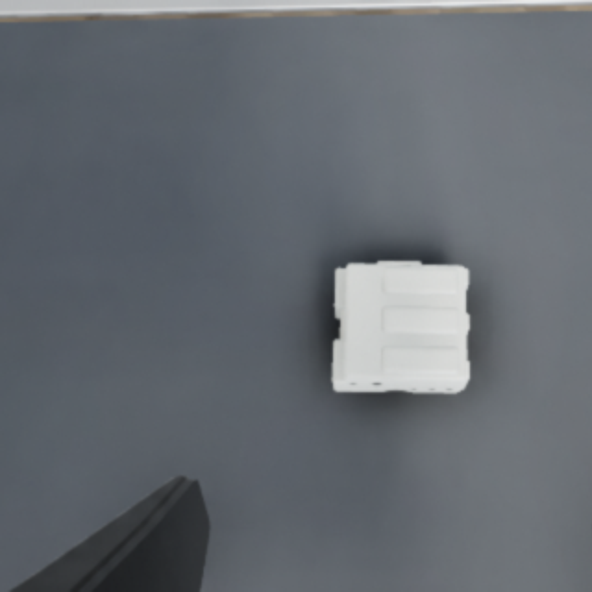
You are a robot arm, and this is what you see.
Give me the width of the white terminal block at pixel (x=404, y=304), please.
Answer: 2.4 cm
